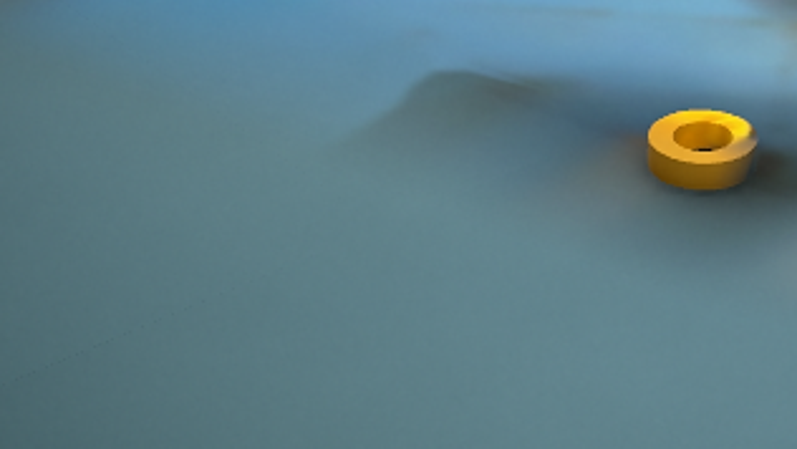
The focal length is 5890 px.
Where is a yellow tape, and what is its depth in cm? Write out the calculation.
Position in the image: (725, 129)
Endpoints: (648, 150), (756, 150)
Size in the image = 756 - 648 = 108 px
Physical size ≈ 7.0 cm
Distance from the camera = focal length · physical size / size in the image = 5890 · 7.0 / 108 = 381.8 cm
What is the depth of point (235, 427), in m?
3.564
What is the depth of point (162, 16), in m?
4.031
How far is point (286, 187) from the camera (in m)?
3.826
